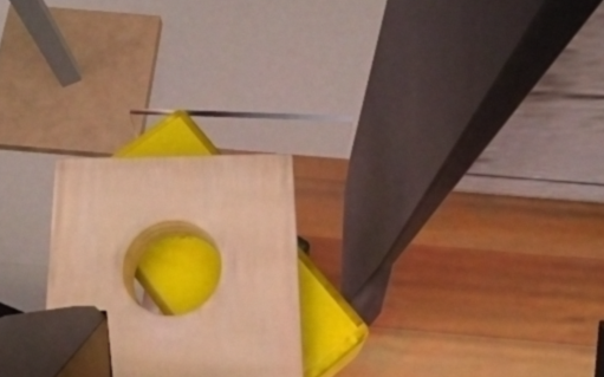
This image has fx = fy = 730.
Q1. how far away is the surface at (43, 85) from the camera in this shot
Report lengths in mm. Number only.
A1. 831

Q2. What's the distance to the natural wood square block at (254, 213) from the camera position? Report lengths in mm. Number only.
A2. 130

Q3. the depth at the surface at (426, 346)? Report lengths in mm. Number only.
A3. 215

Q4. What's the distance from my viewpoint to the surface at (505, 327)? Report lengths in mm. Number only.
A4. 218

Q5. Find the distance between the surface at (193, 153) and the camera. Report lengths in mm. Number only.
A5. 145

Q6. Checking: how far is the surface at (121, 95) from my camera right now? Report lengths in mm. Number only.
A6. 827

